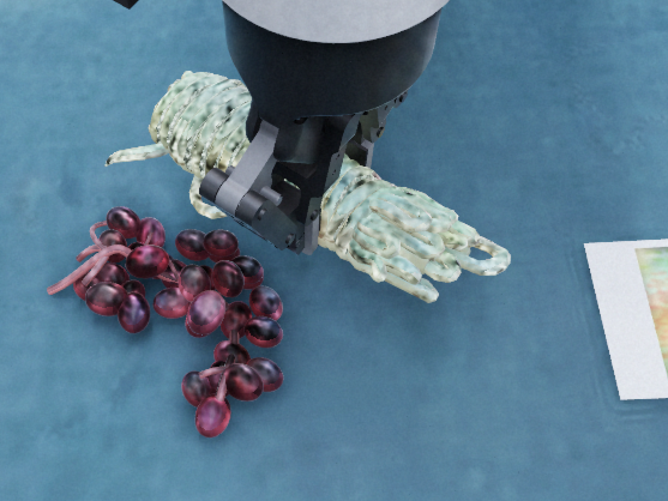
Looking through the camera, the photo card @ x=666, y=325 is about 51.9 cm away.
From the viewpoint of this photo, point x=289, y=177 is 38.6 cm away.
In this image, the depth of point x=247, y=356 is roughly 49.2 cm.
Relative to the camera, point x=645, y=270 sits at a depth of 53.4 cm.
